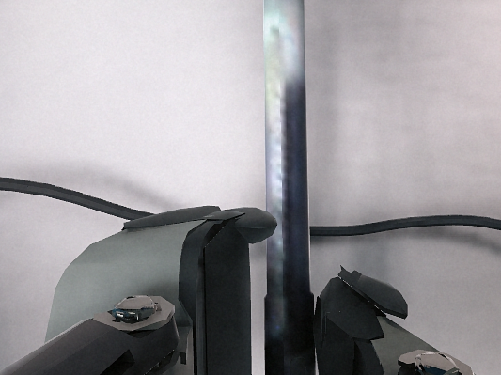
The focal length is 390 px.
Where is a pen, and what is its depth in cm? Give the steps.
Location: (286, 106)
Edge pixels: (265, 187), (308, 186)
Size in pixels = √((308 - 265)² + (187 - 186)²) = 43 px
True size ≈ 1.1 cm
Distance from the camera = focal length × true size / size in pixels = 390 × 1.1 / 43 = 10.0 cm
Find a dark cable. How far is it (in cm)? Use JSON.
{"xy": [447, 222], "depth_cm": 13.8}
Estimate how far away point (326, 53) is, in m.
0.15
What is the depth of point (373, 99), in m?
0.15
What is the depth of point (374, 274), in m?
0.14
